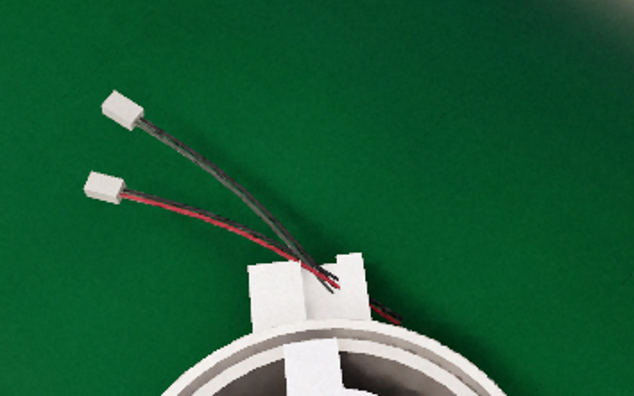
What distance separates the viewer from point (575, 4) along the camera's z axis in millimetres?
221

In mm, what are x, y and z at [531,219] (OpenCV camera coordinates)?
(51, 5, 183)

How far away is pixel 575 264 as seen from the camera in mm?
176

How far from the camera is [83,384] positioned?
16.6 centimetres

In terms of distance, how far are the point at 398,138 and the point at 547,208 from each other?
0.135 ft

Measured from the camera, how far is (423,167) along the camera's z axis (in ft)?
0.633

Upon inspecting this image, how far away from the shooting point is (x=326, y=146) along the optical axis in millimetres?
198

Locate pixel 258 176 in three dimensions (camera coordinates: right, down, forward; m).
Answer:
(-0.014, -0.005, 0.194)

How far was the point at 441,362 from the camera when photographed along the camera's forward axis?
111mm

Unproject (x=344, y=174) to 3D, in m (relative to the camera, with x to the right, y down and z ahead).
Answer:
(0.007, -0.005, 0.193)

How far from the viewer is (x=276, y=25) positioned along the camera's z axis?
222 mm

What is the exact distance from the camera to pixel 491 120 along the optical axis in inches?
7.86

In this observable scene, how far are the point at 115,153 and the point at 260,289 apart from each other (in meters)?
0.074

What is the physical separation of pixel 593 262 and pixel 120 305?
0.109 metres

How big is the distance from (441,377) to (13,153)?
0.449ft

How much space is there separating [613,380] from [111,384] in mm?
108

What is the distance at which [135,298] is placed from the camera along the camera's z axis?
17.7 centimetres
